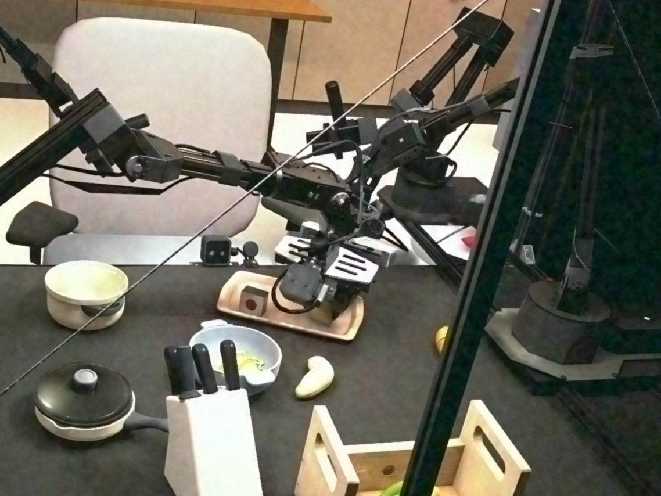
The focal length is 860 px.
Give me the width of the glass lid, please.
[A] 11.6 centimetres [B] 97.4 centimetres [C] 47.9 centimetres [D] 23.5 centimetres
[A]

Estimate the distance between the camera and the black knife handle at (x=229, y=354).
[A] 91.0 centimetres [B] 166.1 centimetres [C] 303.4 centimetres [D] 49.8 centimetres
[A]

